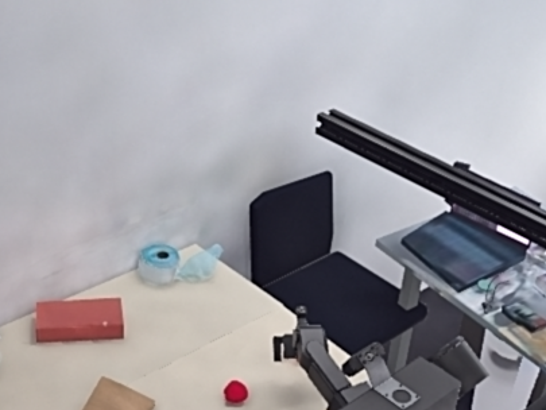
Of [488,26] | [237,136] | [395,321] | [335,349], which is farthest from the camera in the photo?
[488,26]

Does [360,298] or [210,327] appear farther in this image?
[360,298]

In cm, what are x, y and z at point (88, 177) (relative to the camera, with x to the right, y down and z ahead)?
(-50.0, -7.4, 281.1)

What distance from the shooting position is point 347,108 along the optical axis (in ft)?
11.415

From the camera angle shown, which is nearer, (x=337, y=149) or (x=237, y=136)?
(x=237, y=136)

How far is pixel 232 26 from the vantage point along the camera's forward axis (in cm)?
293.3

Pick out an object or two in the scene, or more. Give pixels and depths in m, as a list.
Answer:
- red rectangular block [93, 312]: 2.828 m
- light blue plastic roll [165, 273]: 3.015 m

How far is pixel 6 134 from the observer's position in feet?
8.414

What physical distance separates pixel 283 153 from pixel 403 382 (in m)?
1.469

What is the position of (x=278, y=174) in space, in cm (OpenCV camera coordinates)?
(1.9, -10.0, 337.9)

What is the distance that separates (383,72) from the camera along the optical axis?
3.531 meters

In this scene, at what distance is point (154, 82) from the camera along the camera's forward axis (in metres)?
2.824

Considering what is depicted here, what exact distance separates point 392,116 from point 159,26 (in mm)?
1206

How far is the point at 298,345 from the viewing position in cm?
252.7

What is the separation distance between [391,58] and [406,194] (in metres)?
0.673

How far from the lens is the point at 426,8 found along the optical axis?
11.617 feet

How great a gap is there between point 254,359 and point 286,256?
0.821m

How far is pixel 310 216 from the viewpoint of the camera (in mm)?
3561
